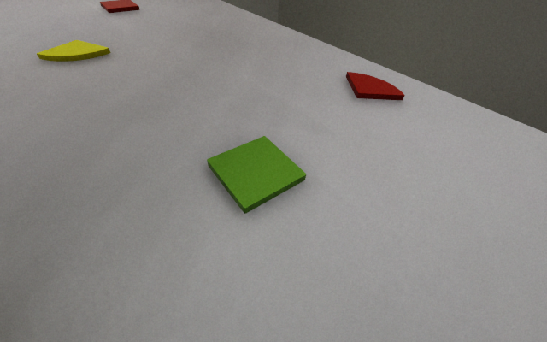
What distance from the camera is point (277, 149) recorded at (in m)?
0.088

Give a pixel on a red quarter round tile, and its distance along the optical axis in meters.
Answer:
(363, 91), 0.123 meters

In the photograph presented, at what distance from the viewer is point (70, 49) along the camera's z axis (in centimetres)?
13.6

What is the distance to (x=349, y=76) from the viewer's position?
0.443 feet

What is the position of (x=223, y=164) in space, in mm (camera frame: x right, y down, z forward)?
(-17, -2, 81)

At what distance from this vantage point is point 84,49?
137 millimetres

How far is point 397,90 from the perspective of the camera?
12.6 cm

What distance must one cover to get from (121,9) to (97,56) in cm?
9.5

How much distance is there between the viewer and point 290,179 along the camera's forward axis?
3.06 inches

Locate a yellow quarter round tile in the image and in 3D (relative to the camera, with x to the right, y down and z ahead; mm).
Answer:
[67, 50], at (-116, -68, 134)

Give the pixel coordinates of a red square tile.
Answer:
(128, 5)

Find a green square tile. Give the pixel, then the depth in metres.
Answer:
(262, 182), 0.076 metres

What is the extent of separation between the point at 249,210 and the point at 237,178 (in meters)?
0.012

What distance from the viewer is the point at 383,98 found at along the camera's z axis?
0.407 ft

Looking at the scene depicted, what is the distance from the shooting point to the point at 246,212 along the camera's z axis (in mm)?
71

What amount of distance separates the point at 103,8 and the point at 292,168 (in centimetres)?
23.6

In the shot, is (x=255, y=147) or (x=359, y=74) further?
(x=359, y=74)

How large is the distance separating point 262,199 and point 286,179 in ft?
0.036

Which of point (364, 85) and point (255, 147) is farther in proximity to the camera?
point (364, 85)

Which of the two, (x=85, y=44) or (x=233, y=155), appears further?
(x=85, y=44)

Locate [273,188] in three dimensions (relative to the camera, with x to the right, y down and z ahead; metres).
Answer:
(0.000, 0.005, 0.075)
